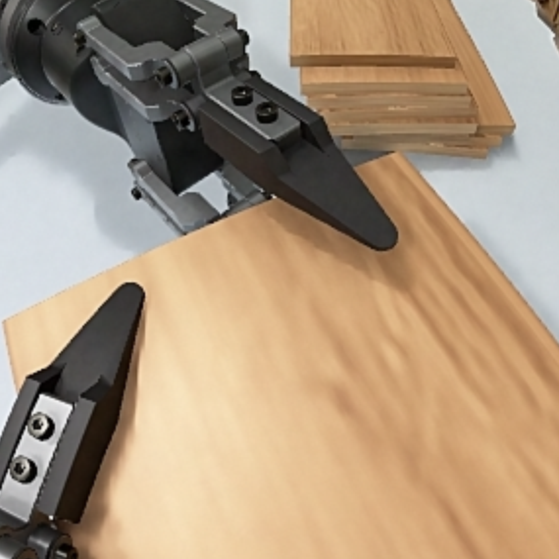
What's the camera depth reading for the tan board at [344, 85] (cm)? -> 35.4 cm
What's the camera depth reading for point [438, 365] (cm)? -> 11.3 cm
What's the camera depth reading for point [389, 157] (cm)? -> 14.9 cm
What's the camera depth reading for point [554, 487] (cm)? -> 9.5 cm
